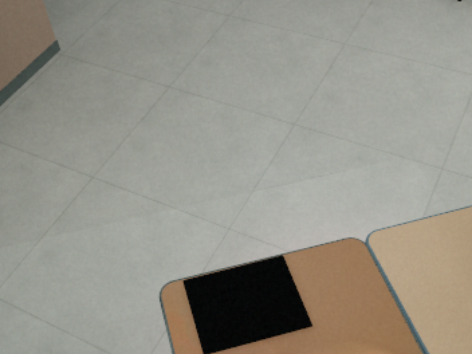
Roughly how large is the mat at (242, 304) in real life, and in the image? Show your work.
Physical span ≈ 29.8 cm
Opposite edges: (193, 318), (297, 290)
Span in the image = sqrt((297 - 193)^2 + (318 - 290)^2) = 108 px
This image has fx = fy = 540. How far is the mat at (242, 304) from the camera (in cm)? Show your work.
Depth = focal length * physical span / span in the image = 540 * 29.8 / 108 = 149.0 cm
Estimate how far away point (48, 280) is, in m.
2.48
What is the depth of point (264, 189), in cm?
271.8
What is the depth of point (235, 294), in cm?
150.3
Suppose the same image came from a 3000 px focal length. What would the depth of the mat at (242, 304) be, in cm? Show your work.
Depth = focal length * physical span / span in the image = 3000 * 29.8 / 108 = 827.8 cm
